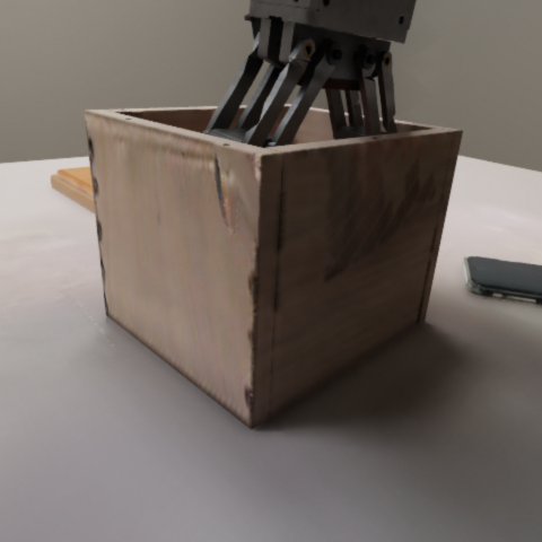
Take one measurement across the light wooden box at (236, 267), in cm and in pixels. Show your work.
True span ≈ 21.5 cm
Opposite edges: (100, 266), (434, 269)
Span in the image = √((434 - 100)² + (269 - 266)²) = 334 px
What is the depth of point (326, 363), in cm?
26.6
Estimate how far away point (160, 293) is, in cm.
26.3
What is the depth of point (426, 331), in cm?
33.3
